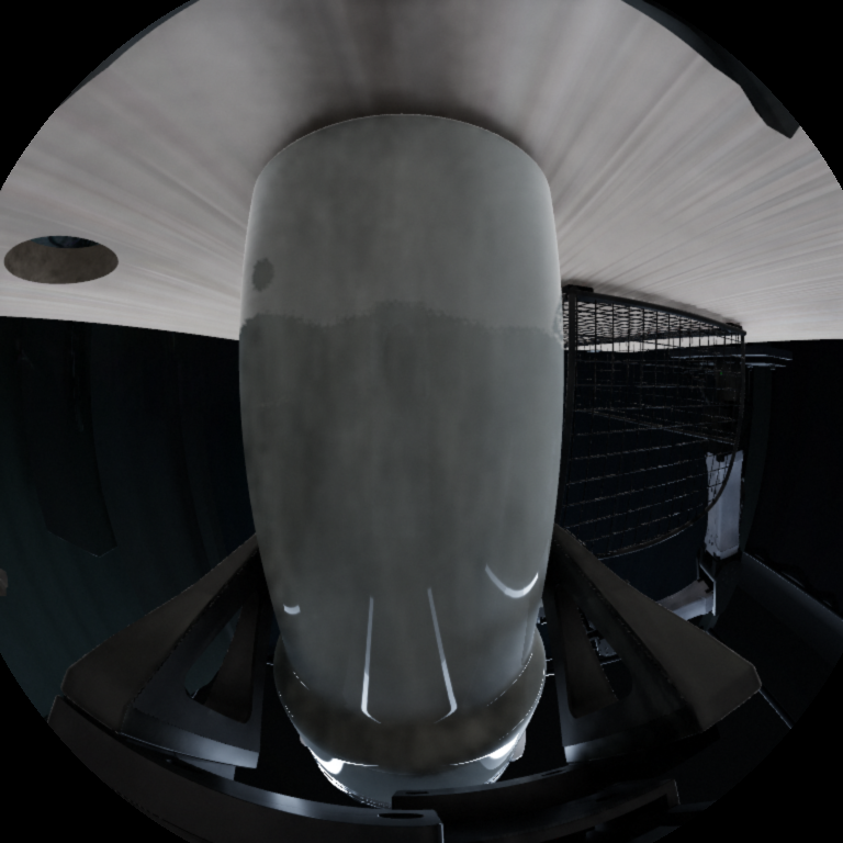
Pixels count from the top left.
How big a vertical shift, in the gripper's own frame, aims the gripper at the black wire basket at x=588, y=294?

Looking through the wrist camera, the vertical separation between the gripper's forward line and the black wire basket at x=588, y=294 is 6.2 cm up.

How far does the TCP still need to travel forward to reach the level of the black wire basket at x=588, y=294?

Ignoring sideways offset, the black wire basket at x=588, y=294 is ahead of the fingertips along the approach axis by 9.5 cm.

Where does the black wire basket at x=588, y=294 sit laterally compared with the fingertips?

The arm's lateral step to align the jaws with the black wire basket at x=588, y=294 is 9.3 cm right.

